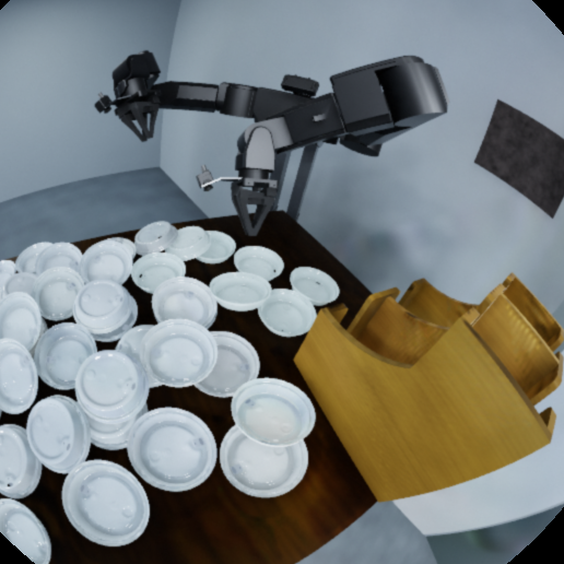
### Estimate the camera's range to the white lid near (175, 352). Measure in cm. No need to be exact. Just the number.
28

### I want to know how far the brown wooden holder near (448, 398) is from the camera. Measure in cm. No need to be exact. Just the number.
15

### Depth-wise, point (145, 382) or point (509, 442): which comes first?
point (509, 442)

